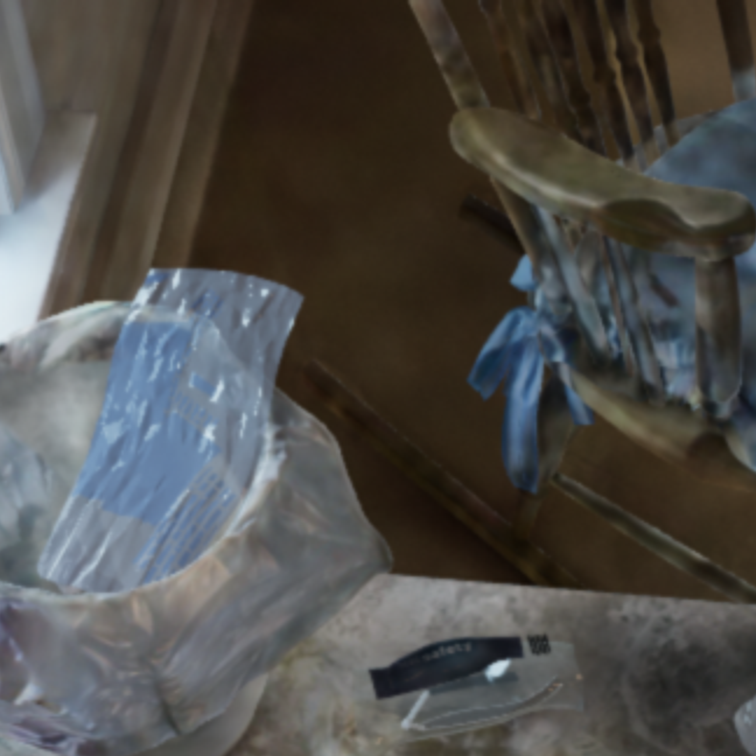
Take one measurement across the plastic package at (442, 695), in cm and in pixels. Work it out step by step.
Real span ≈ 14.9 cm
Opposite edges: (354, 721), (573, 657)
Apparent span = √((573 - 354)² + (721 - 657)²) = 228 px
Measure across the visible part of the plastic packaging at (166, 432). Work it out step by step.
Real span ≈ 9.8 cm
Opposite edges: (102, 410), (256, 464)
Apparent span = √((256 - 102)² + (464 - 410)²) = 163 px
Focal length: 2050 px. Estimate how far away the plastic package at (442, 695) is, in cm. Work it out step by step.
Depth = focal length · real span / apparent span = 2050 · 14.9 / 228 = 134.0 cm
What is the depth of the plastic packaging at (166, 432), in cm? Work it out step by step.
Depth = focal length · real span / apparent span = 2050 · 9.8 / 163 = 123.3 cm
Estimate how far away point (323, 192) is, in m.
2.46
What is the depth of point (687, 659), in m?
1.39
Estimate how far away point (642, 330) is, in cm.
162.3
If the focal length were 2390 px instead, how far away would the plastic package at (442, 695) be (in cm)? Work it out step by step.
Depth = focal length · real span / apparent span = 2390 · 14.9 / 228 = 156.2 cm
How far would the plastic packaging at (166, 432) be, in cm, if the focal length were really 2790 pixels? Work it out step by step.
Depth = focal length · real span / apparent span = 2790 · 9.8 / 163 = 167.7 cm
